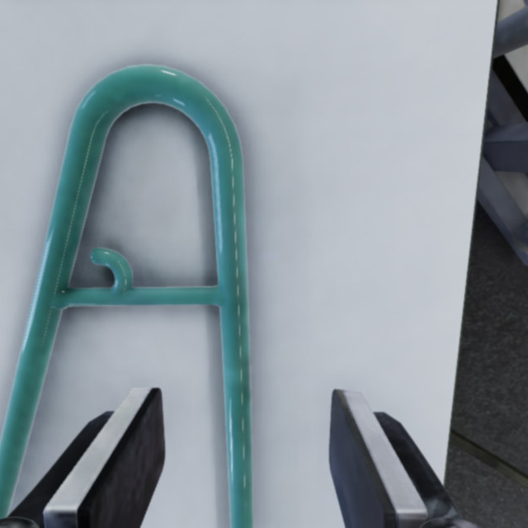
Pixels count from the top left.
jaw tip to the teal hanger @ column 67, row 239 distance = 2.7 inches
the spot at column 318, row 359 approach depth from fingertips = 1.3 inches
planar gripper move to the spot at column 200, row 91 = left 0.4 inches, up 3.2 inches
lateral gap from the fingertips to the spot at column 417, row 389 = right 2.4 inches
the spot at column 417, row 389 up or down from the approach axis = down
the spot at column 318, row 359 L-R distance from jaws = right 0.9 inches
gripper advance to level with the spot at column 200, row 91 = 0.5 inches
